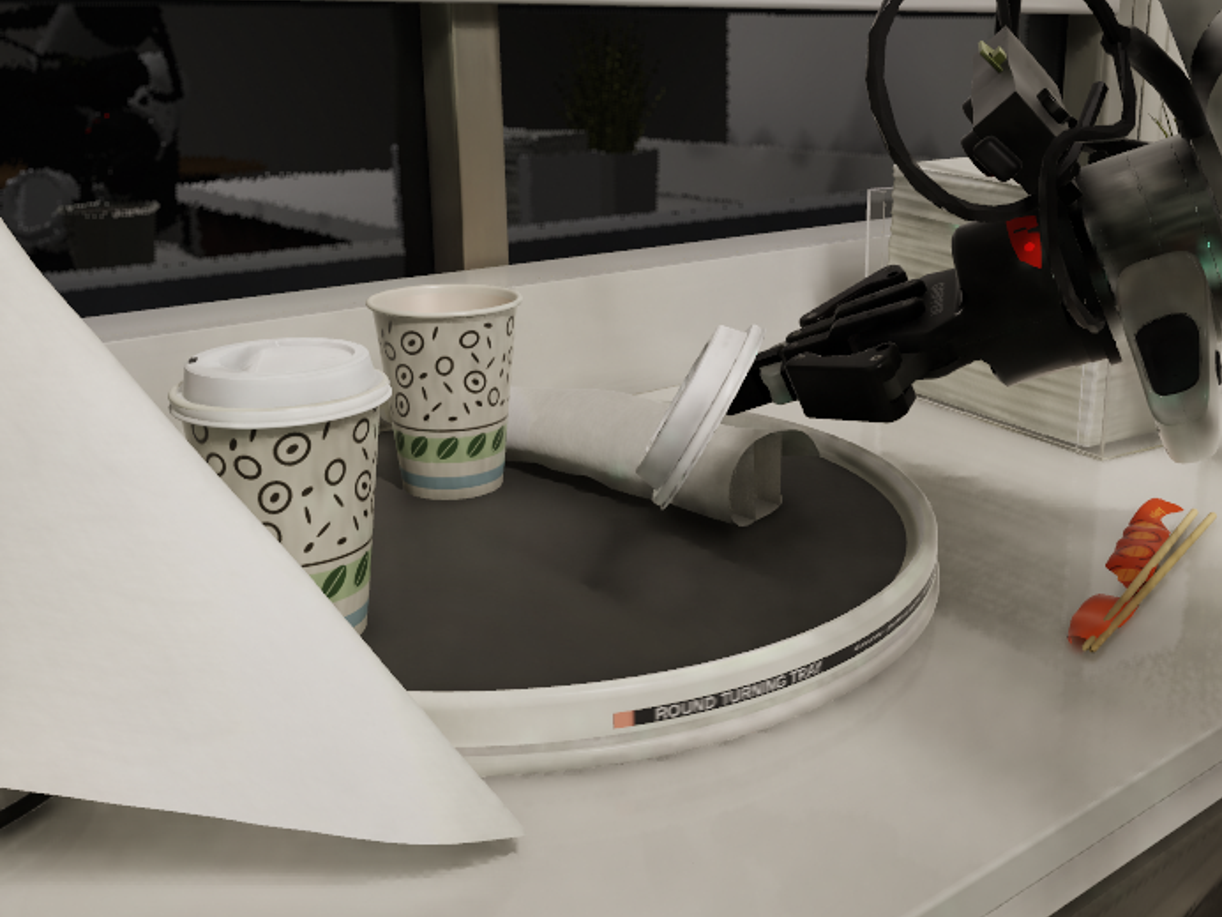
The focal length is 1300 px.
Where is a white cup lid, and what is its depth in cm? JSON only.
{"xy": [687, 416], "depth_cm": 53.7}
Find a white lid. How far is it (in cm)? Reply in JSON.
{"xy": [274, 378], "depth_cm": 51.7}
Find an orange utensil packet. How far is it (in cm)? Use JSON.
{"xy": [1123, 564], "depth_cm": 70.3}
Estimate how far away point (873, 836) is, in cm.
46.6
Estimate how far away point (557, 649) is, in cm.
56.4
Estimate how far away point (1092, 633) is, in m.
0.615
